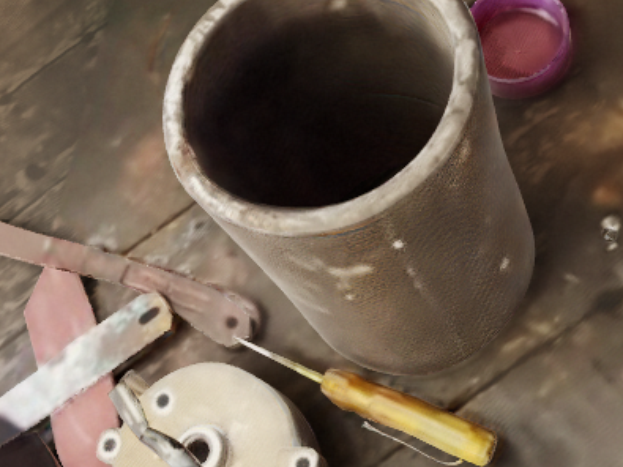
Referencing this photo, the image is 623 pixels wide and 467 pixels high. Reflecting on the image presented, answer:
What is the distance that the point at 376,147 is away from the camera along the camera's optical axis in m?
0.489

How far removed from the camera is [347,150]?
48.3 cm

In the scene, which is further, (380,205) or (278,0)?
(278,0)

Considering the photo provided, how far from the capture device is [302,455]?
0.428 m

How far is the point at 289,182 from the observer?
46.2 cm

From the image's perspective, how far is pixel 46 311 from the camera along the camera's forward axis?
0.525 meters

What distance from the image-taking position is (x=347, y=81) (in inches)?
16.87

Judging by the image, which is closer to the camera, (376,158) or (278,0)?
(278,0)

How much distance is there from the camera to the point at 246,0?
1.228 feet

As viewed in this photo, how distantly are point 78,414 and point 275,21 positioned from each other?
217 millimetres

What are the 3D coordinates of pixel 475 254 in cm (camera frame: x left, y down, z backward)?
(-6.0, 0.8, -39.0)

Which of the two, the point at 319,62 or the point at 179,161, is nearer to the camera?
the point at 179,161

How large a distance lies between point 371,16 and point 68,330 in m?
0.228

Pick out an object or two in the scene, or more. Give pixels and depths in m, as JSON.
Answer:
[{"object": "yellow handled screwdriver", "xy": [387, 407], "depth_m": 0.448}, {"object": "dark hollow cylinder", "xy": [410, 261], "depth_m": 0.360}, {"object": "silvery metal bracket", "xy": [130, 321], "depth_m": 0.508}, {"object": "reddish-brown flat metal bar", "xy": [68, 257], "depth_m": 0.540}]

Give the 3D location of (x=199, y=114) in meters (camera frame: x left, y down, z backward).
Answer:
(0.040, -0.043, -0.379)

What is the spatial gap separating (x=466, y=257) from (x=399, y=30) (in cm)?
8.8

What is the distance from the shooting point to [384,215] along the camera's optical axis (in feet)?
1.070

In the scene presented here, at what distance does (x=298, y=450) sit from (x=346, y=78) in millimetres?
152
